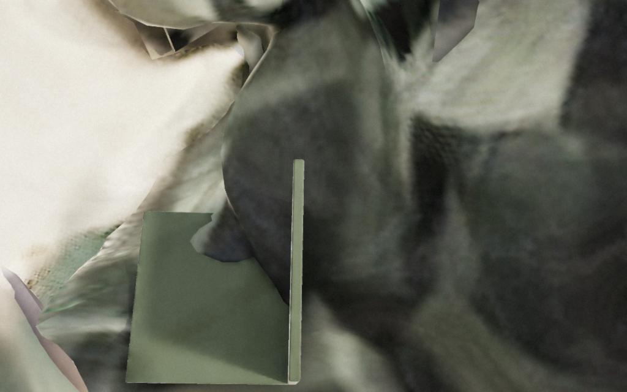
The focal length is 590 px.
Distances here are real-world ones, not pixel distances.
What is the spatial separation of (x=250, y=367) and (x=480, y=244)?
0.214 feet

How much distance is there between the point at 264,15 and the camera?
158mm

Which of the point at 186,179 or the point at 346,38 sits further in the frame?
the point at 186,179

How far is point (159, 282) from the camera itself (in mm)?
155

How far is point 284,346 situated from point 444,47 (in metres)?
0.086

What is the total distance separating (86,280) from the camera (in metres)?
0.163

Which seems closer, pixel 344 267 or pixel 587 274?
pixel 587 274

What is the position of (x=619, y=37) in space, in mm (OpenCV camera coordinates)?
(62, -32, 119)

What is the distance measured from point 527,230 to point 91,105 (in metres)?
0.138

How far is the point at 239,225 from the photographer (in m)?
0.158

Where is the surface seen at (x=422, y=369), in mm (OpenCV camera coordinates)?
(30, 48, 161)

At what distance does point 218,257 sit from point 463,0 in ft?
0.297

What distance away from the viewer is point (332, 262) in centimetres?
14.5

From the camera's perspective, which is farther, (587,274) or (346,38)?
(346,38)

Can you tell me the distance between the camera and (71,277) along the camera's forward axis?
0.549 ft

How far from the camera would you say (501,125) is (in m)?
0.118

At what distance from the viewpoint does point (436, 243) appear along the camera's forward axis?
0.136 m

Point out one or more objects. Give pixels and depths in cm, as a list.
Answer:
- dark green corner protector [176, 339]: 15.1 cm
